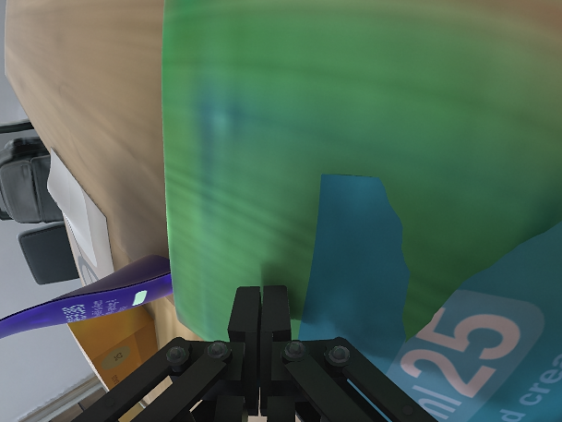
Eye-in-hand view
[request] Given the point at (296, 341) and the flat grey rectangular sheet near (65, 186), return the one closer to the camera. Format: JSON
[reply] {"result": "point at (296, 341)"}
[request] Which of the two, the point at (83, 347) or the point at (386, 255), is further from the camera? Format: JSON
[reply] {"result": "point at (83, 347)"}
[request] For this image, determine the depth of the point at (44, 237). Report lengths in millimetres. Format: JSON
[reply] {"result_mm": 1189}
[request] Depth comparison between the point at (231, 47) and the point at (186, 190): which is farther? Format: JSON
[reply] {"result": "point at (186, 190)"}
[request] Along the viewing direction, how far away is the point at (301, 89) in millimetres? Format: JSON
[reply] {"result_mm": 65}
